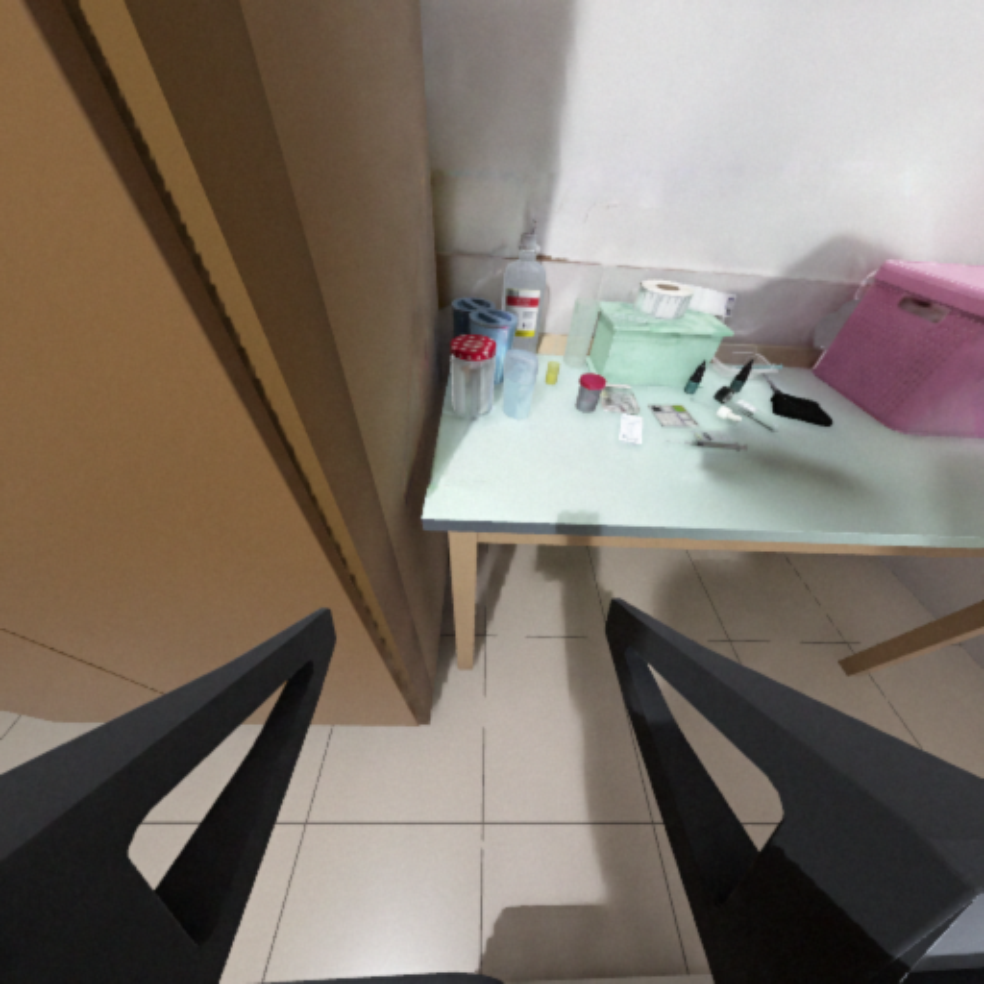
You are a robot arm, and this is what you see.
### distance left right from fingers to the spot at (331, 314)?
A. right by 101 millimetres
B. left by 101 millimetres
B

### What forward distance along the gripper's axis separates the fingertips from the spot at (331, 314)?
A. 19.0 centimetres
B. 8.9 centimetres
A

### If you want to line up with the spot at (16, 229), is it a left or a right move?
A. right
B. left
B

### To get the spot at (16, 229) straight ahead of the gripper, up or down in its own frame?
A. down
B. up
B

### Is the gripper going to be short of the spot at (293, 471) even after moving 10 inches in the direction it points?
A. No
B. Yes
A

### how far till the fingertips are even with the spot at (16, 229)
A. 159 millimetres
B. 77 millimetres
B

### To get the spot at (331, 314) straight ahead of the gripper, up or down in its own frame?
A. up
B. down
A

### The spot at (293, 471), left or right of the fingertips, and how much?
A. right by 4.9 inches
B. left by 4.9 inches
B

